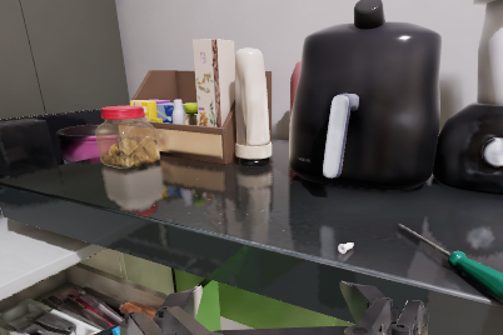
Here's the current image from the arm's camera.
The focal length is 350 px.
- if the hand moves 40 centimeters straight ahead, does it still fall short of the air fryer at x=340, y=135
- No.
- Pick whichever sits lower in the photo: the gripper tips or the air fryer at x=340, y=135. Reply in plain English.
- In the photo, the gripper tips appear lower than the air fryer at x=340, y=135.
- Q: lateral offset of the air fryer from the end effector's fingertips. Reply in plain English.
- It comes to 11.7 centimeters right.
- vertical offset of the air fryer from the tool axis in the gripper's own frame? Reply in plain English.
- Shift 12.9 centimeters up to line up.
